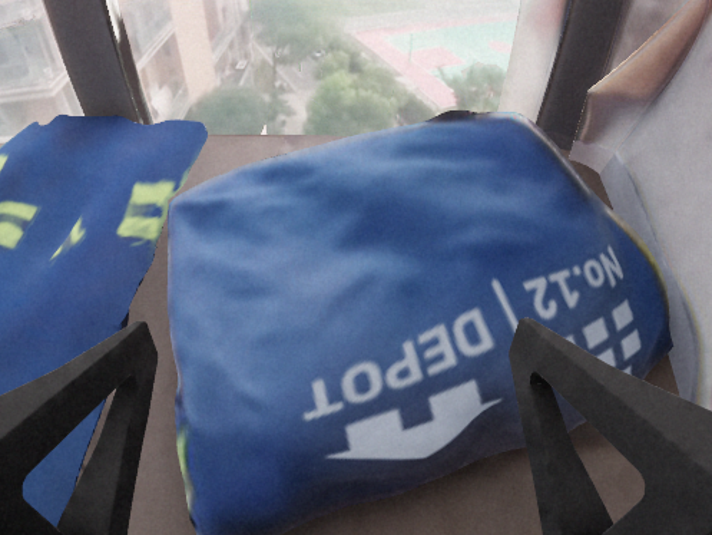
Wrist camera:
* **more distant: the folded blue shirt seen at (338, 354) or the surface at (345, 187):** surface at (345, 187)
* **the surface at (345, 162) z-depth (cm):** 32.1
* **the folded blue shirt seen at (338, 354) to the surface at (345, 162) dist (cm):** 15.6
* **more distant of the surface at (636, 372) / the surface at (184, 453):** surface at (636, 372)
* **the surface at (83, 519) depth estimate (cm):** 7.7
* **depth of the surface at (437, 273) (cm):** 26.8
